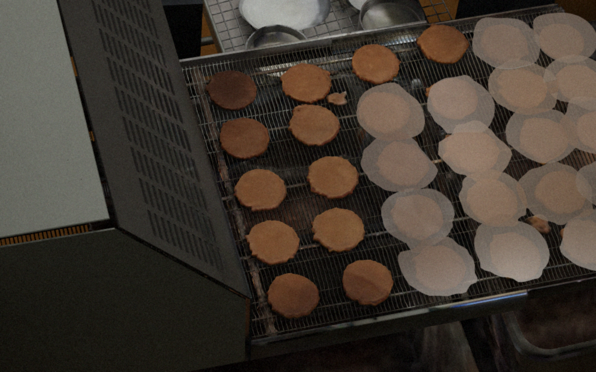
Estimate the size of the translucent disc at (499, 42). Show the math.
Actual size: about 13.0 cm
Opposite edges: (472, 42), (539, 44)
Size in pixels = sqrt((539 - 472)^2 + (44 - 42)^2) = 67 px
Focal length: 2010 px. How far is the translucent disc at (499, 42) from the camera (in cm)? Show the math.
Distance from the camera = focal length * actual size / size in pixels = 2010 * 13.0 / 67 = 390.0 cm
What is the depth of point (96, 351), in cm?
324.8
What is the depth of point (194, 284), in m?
3.171
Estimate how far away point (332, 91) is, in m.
4.008
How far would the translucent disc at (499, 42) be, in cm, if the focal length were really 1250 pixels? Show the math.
Distance from the camera = focal length * actual size / size in pixels = 1250 * 13.0 / 67 = 242.5 cm
